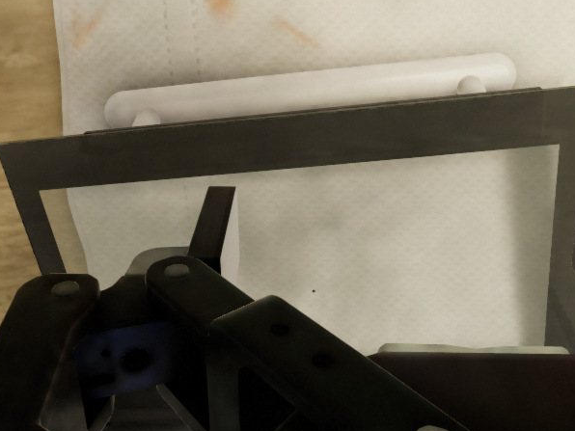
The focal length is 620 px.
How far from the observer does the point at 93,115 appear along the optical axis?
1.083 ft

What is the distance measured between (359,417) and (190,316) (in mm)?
36

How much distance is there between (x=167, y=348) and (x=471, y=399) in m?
0.054

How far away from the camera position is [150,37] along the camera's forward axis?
31.2 cm

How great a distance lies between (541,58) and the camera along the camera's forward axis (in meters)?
0.304

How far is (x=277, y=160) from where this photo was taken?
0.911 ft

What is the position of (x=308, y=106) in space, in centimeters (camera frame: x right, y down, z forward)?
(1.0, -5.3, 29.7)

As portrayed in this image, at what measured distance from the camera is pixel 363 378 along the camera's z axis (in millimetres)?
81

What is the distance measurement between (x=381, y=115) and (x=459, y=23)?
79 millimetres

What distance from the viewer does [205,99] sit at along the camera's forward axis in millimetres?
299

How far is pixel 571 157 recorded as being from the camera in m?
0.271

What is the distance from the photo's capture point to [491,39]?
303mm

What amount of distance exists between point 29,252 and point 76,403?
0.951ft

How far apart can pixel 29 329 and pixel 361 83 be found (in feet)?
0.734

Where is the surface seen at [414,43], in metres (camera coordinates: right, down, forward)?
(0.064, -0.086, 0.306)

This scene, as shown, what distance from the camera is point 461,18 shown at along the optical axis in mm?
302

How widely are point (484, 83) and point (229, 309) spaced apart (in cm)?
22.5

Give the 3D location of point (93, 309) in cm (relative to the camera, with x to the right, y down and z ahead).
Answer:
(-3.3, 1.6, 10.4)
